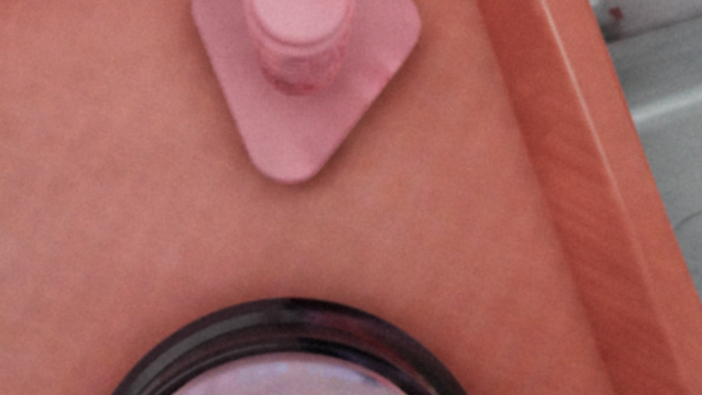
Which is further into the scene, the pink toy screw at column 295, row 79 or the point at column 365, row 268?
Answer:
point at column 365, row 268
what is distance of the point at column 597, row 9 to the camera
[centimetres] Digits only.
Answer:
17.5
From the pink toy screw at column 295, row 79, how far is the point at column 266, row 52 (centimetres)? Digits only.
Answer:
1.6
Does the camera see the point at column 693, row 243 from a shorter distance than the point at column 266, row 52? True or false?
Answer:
False.
